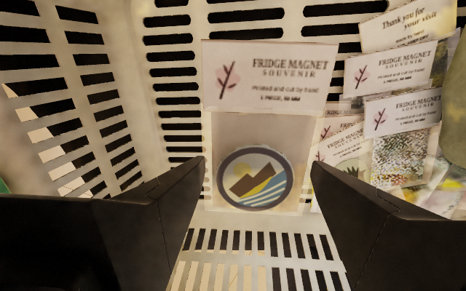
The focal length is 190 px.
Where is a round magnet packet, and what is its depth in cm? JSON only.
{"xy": [273, 140], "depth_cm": 9.9}
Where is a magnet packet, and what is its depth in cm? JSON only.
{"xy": [394, 64], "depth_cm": 14.6}
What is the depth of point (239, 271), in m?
0.18
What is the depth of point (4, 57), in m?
0.15
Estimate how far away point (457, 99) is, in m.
0.13
